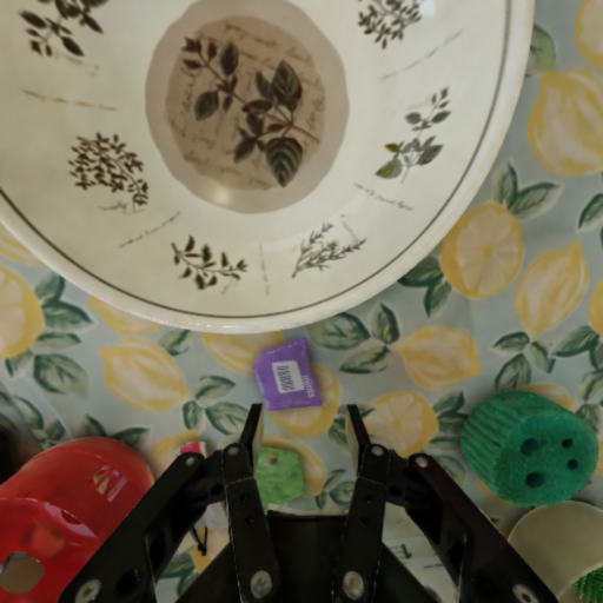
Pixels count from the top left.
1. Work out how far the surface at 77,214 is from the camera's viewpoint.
176 mm
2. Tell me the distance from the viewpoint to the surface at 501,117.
147 mm
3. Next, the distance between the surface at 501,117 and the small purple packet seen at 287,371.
227 mm
